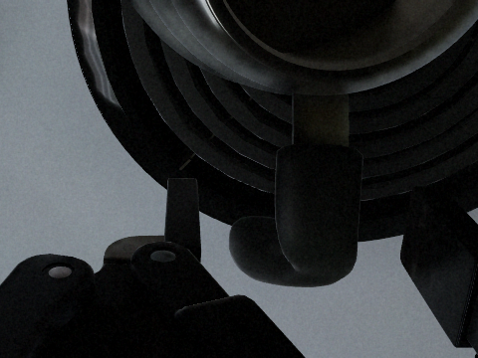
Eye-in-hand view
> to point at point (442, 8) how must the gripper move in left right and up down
Correction is 2.1 inches to the right and 1.6 inches up.
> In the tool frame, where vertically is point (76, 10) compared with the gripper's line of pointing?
Shift 1.2 inches up to line up.
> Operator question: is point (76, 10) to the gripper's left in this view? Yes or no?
Yes.
